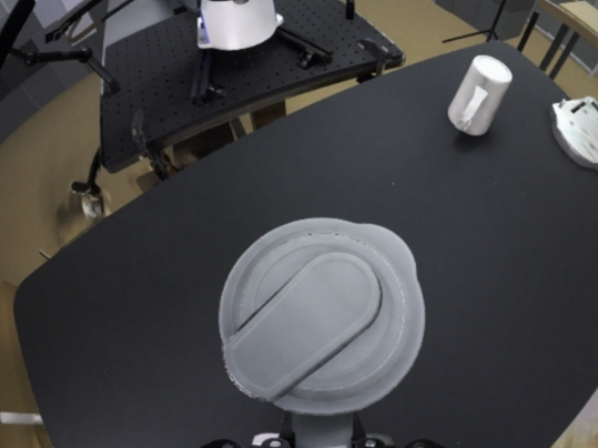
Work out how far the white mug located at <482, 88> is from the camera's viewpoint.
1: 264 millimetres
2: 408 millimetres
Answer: 2
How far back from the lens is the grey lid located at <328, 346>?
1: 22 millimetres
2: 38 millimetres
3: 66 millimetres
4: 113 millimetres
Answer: 4
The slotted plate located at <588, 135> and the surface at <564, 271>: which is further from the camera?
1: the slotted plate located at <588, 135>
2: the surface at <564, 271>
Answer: 1
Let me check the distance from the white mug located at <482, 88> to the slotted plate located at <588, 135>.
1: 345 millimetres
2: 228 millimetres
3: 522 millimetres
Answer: 1
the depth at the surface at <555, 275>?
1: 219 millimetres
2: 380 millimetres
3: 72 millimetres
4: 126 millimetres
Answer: 2
